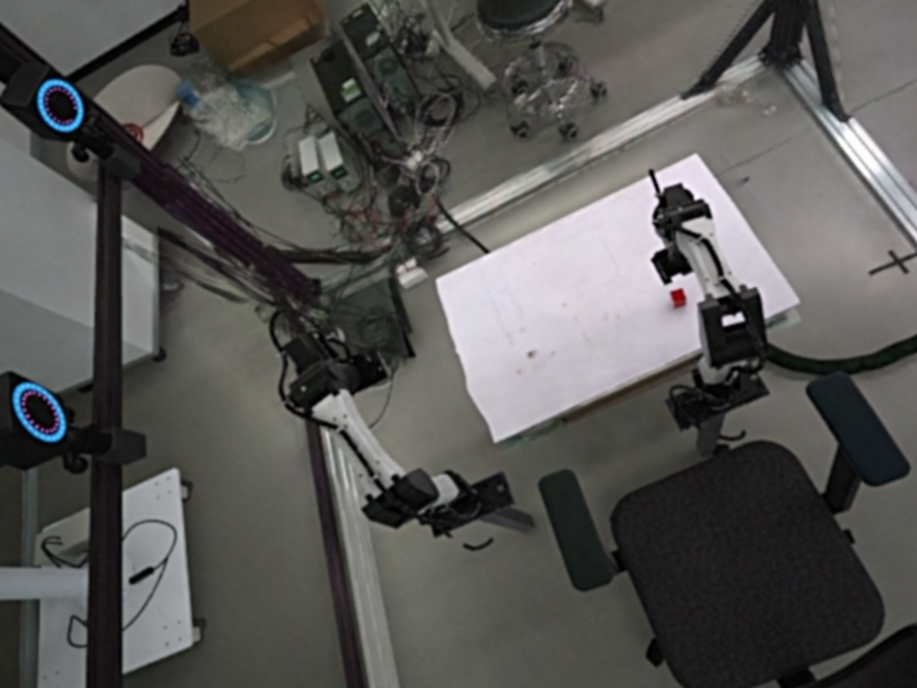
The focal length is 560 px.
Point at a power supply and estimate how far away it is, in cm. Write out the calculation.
Pixel: (330, 149)
Opposite edges: (325, 135), (352, 189)
Apparent size = √((352 − 325)² + (189 − 135)²) = 60 px
Real size ≈ 26.9 cm
Distance = focal length × real size ÷ apparent size = 560 × 26.9 ÷ 60 = 251.1 cm
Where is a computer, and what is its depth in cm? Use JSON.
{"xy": [345, 97], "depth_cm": 230.3}
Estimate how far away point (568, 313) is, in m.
1.442
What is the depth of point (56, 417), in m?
1.010
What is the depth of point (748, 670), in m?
1.189
